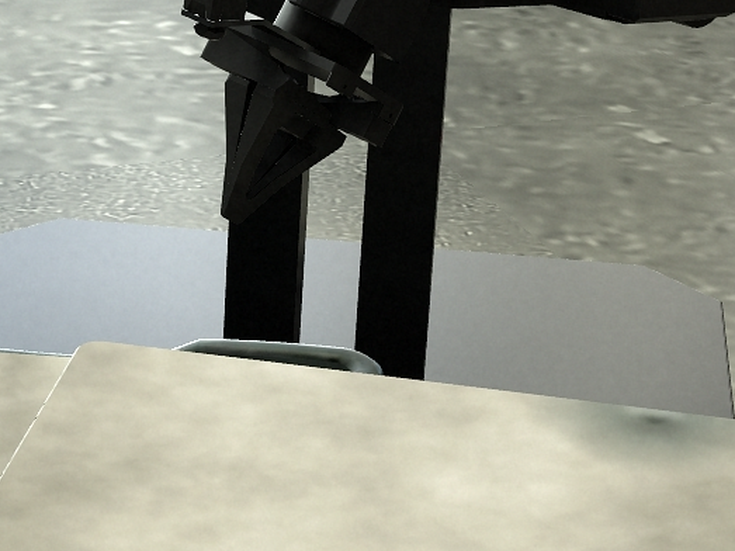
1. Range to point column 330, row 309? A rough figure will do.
236 cm.
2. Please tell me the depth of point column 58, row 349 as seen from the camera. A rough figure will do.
Looks like 227 cm.
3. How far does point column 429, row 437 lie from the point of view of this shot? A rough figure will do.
Roughly 151 cm.
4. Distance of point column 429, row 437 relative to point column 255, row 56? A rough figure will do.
It comes to 28 cm.
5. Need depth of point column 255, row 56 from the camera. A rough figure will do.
168 cm, roughly.
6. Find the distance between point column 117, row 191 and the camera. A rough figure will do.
Maybe 322 cm.
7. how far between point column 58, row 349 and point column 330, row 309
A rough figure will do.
The distance is about 23 cm.
